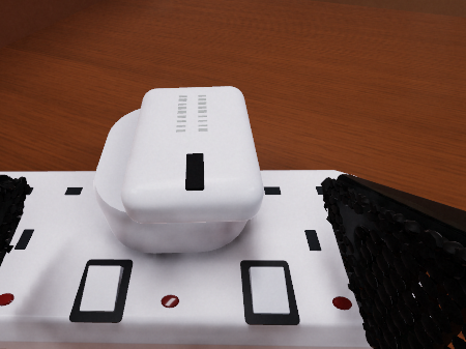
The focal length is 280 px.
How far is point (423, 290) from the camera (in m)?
0.05
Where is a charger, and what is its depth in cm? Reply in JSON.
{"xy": [199, 135], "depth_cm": 8.6}
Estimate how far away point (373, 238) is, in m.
0.06
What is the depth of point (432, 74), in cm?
23.4
